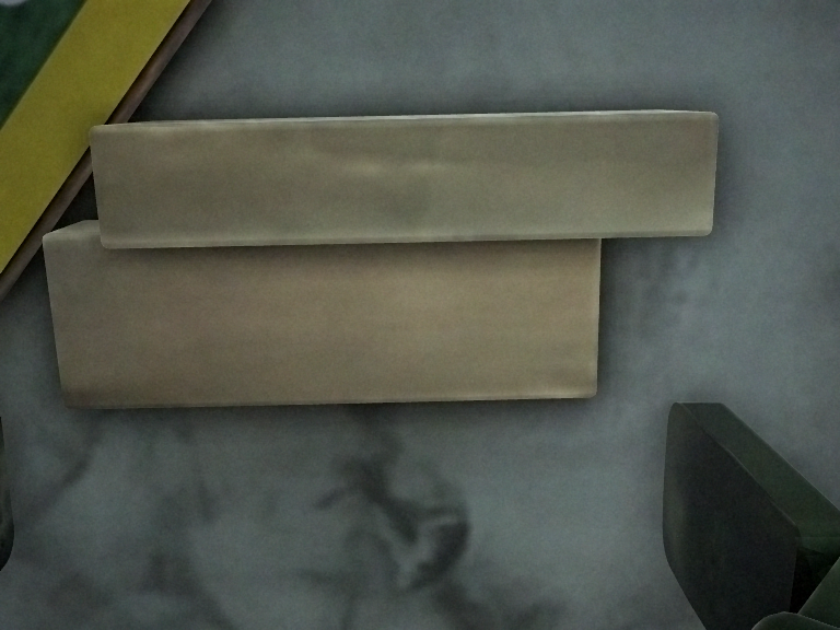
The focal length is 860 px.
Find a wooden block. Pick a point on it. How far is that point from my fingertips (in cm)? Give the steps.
Where the fingertips would meet: pixel (347, 440), depth ≈ 12.4 cm
Wooden block: pixel (299, 159), depth ≈ 10.2 cm
Forward = object depth - fingertip depth = 10.2 - 12.4 = -2.2 cm
Right of the fingertips ≈ -0.4 cm
Down from the fingertips ≈ -3.7 cm
Distance = √(forward² + right² + down²) = √((-2.2)² + (-0.4)² + (-3.7)²) = 4.3 cm
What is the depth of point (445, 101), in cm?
12.6
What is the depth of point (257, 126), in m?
0.102
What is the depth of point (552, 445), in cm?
13.9
